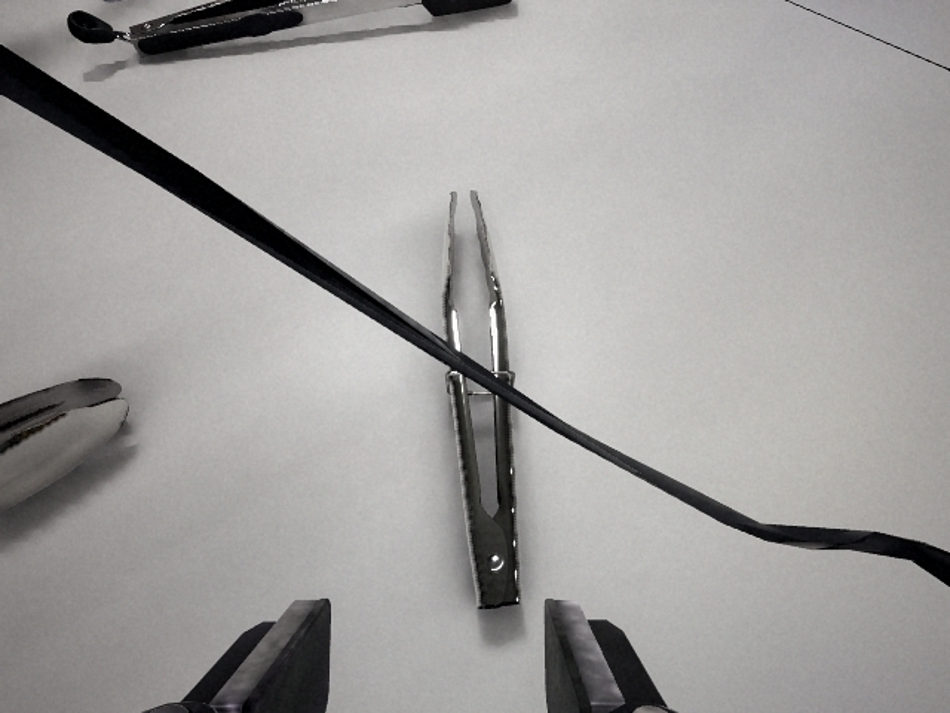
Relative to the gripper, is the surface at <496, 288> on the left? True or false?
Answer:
False.
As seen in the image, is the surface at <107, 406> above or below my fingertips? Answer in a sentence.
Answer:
The surface at <107, 406> appears above the fingertips in the image.
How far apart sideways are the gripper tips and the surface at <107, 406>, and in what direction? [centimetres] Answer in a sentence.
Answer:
Relative to the jaws, the side-to-side position of the surface at <107, 406> is 14.2 cm left.
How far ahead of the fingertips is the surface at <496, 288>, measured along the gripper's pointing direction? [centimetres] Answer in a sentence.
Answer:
For the fingertips to be even with the surface at <496, 288>, the arm must advance 12.7 cm.
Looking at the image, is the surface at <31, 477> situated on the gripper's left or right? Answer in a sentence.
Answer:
Relative to the gripper, the surface at <31, 477> is on the left.
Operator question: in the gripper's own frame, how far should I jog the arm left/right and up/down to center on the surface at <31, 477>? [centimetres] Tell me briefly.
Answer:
Shift 16.7 cm left and 1.6 cm up.
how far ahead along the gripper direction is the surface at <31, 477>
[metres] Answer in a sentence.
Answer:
The along-axis distance from the fingertips to the surface at <31, 477> works out to 0.100 m.
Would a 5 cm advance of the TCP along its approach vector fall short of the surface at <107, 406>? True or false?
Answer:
True.
